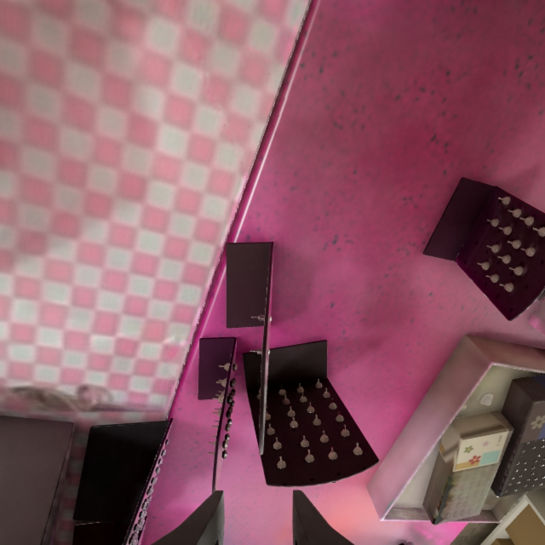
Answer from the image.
[request] What's the depth of the black earring display stand @ (x=246, y=278) in this frame, in mm?
[reply] 258 millimeters
[request] Which is the more faraway one, pixel (x=220, y=400) or the rectangular case @ (x=476, y=446)?
[reply] the rectangular case @ (x=476, y=446)
[request] the camera and the large black stud display @ (x=104, y=481) less than 600 millimeters apart?
[reply] yes
[request] I'm checking: pixel (x=392, y=307) further than 100 millimeters from the camera?
[reply] yes
[request] what is distance of pixel (x=275, y=69) to the camera
[mm]
[reply] 207 millimeters
[request] Distance between the black earring display stand @ (x=246, y=278) and the rectangular case @ (x=476, y=446) please
[mm]
[reply] 227 millimeters
[request] What distance is pixel (x=461, y=524) from the camera at, in mm?
[reply] 466 millimeters
